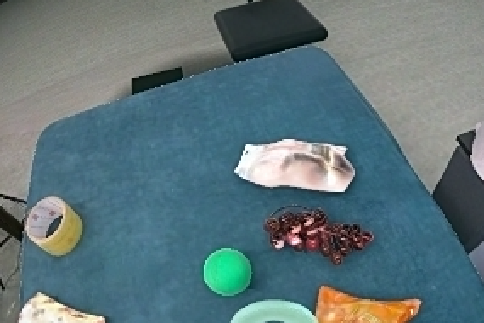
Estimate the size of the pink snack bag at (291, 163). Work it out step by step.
Actual size ≈ 18.0 cm
Opposite edges: (241, 159), (352, 169)
Size in the image = sqrt((352 - 241)^2 + (169 - 159)^2) = 111 px
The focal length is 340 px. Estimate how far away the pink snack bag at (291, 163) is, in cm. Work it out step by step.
Depth = focal length * actual size / size in the image = 340 * 18.0 / 111 = 55.1 cm
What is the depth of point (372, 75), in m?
1.854
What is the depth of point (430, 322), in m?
0.370
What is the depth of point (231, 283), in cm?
38.4
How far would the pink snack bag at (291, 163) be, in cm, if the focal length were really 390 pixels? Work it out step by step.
Depth = focal length * actual size / size in the image = 390 * 18.0 / 111 = 63.2 cm
